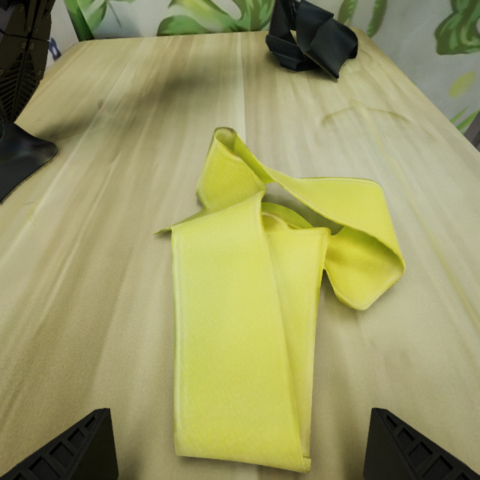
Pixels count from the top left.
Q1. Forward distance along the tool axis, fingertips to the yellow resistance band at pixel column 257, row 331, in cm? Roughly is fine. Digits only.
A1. 3

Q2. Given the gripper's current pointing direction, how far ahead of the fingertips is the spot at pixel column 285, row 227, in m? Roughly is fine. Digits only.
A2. 0.08

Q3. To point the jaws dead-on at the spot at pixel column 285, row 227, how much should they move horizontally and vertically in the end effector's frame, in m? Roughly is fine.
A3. 0.03 right, 0.05 up

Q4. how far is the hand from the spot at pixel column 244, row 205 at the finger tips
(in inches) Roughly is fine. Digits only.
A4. 4

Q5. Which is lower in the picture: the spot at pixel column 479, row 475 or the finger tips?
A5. the spot at pixel column 479, row 475

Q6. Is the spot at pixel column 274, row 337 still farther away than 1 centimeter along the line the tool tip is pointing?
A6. yes

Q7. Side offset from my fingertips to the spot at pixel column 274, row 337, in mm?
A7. 15 right

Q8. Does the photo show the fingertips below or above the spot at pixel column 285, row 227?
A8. below

